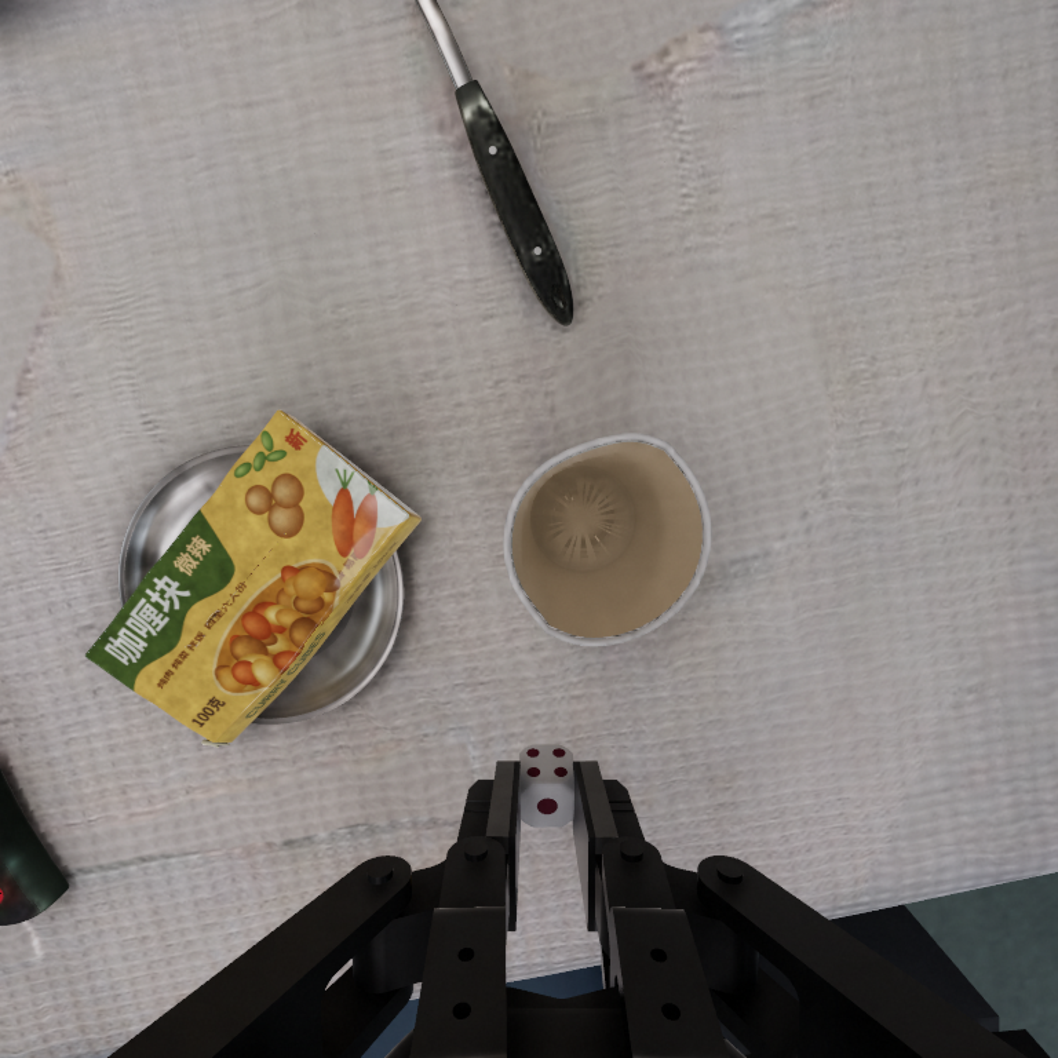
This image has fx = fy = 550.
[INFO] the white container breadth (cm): 7.5
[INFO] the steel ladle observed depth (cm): 24.9
